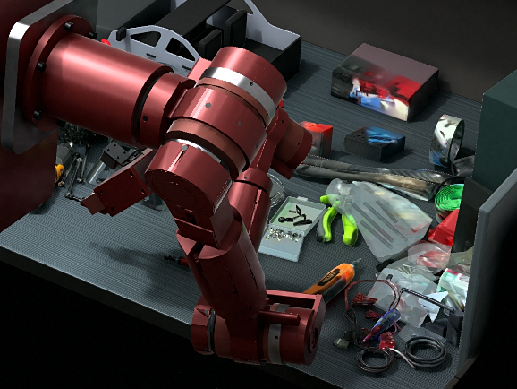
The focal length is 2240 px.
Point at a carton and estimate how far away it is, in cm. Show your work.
Pixel: (362, 77)
Endpoints: (338, 66), (430, 98)
Apparent span = √((430 - 338)² + (98 - 66)²) = 97 px
Real span ≈ 14.6 cm
Distance = focal length × real span / apparent span = 2240 × 14.6 / 97 = 337.2 cm
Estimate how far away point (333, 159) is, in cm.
320.7
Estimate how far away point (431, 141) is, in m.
3.17
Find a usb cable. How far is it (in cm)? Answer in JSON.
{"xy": [351, 334], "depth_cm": 285.8}
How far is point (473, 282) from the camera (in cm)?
259.9
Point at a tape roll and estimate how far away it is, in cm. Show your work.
Pixel: (449, 125)
Endpoints: (439, 165), (453, 116)
Apparent span = √((453 - 439)² + (165 - 116)²) = 51 px
Real span ≈ 7.2 cm
Distance = focal length × real span / apparent span = 2240 × 7.2 / 51 = 316.2 cm
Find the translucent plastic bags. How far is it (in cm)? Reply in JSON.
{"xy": [378, 220], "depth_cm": 303.0}
